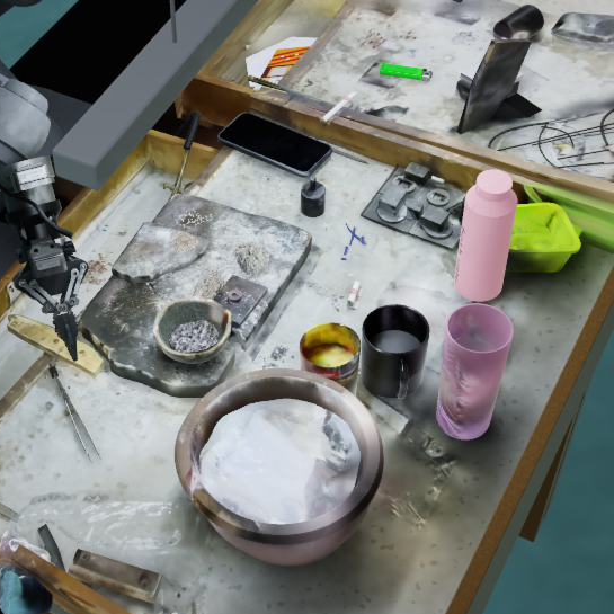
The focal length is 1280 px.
From the camera's point of view, which is nearer: the dark grey rectangular plate @ [398, 202] or the pink drinking glass @ [483, 348]?
=> pink drinking glass
From the camera's point of view, which is nearer: the dark upright plate @ [494, 97] or the round brown bowl @ [260, 478]?
=> round brown bowl
How wide must the gripper open to fit around the round brown bowl @ [260, 478] in m?
=> 0.23
What's the actual width across the pink drinking glass @ [483, 348] in m?
=> 0.07
